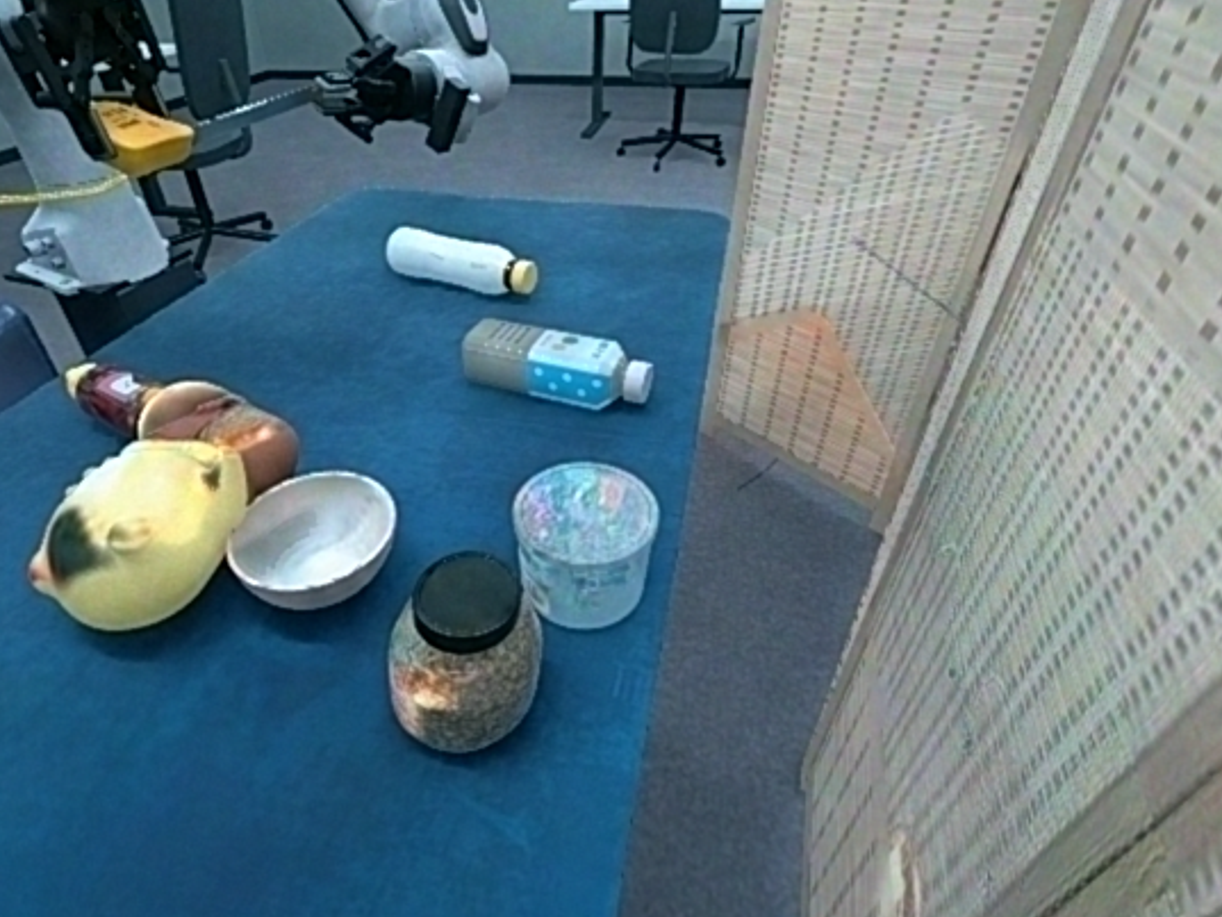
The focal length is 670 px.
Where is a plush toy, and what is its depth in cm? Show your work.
Location: (167, 544)
Opposite edges: (73, 614), (245, 402)
Apparent span = sqrt((245 - 73)**2 + (614 - 402)**2) = 273 px
Actual span ~ 18.8 cm
Depth = focal length * actual span / apparent span = 670 * 18.8 / 273 = 46.1 cm
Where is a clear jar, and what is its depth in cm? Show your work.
Location: (438, 701)
Opposite edges: (389, 678), (538, 669)
Apparent span = sqrt((538 - 389)**2 + (678 - 669)**2) = 149 px
Actual span ~ 8.7 cm
Depth = focal length * actual span / apparent span = 670 * 8.7 / 149 = 39.1 cm
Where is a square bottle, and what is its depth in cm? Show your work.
Location: (592, 365)
Opposite edges: (462, 347), (625, 379)
Apparent span = sqrt((625 - 462)**2 + (379 - 347)**2) = 166 px
Actual span ~ 17.5 cm
Depth = focal length * actual span / apparent span = 670 * 17.5 / 166 = 70.6 cm
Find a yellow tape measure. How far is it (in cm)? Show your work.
Location: (135, 130)
Opposite edges: (127, 107), (153, 170)
Apparent span = sqrt((153 - 127)**2 + (170 - 107)**2) = 68 px
Actual span ~ 5.8 cm
Depth = focal length * actual span / apparent span = 670 * 5.8 / 68 = 57.1 cm
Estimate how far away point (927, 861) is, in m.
0.523
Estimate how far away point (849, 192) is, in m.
1.258
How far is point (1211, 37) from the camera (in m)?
0.359
